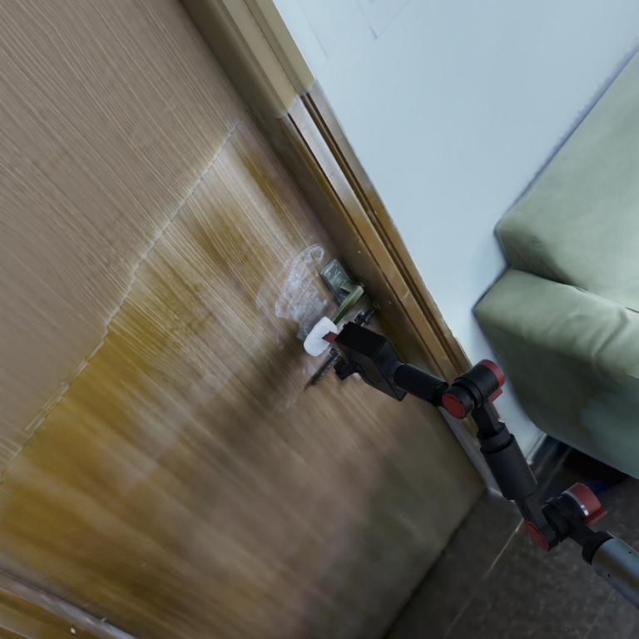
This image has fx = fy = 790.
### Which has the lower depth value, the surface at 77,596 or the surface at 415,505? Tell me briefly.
The surface at 77,596, it seems.

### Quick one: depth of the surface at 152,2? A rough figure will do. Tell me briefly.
Somewhere near 1.1 m.

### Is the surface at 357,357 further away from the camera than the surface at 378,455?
No

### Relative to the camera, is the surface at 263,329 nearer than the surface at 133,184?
No

